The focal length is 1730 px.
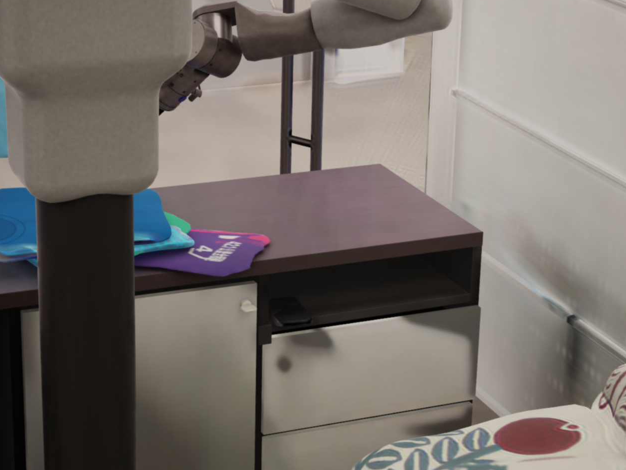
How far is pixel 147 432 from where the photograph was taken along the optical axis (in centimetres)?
276.7

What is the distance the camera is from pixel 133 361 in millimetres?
2368

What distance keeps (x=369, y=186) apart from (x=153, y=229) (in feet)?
1.68

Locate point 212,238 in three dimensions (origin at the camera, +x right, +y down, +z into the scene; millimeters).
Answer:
(-164, 5, 2807)

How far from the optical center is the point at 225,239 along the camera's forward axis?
9.191 ft

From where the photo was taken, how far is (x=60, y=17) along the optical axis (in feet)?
6.89

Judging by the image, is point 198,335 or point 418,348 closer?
point 198,335

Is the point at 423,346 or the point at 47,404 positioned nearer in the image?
the point at 47,404

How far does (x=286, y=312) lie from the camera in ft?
9.28

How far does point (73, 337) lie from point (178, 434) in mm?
535

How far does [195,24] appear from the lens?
250.1 centimetres

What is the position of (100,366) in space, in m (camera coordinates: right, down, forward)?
(-0.285, 0.176, 2.317)

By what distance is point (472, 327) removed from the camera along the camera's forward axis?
9.704 feet

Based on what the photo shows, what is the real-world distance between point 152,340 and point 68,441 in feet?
1.27

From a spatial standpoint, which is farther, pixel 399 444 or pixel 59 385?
pixel 399 444

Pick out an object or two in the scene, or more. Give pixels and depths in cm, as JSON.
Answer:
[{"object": "black rounded slab", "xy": [287, 310], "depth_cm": 283.4}]

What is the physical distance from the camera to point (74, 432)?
2347 millimetres

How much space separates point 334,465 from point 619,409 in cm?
56.3
